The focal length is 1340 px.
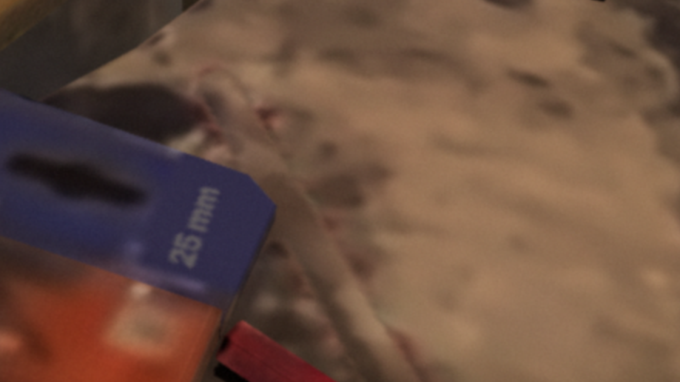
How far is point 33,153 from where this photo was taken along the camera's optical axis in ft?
0.775

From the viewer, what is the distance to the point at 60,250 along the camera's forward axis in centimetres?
22.2

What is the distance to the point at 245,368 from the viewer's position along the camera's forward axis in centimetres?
21.1

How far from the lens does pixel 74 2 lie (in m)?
0.642

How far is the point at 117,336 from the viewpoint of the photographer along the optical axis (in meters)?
0.206

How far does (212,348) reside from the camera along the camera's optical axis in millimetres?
215

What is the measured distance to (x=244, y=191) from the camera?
236 millimetres

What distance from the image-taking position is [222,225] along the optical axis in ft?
0.756

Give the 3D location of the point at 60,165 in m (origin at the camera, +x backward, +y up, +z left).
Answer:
(-0.235, 0.005, 0.049)

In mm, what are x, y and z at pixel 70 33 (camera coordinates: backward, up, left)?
(-653, 78, 133)

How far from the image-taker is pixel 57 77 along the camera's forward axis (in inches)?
26.24
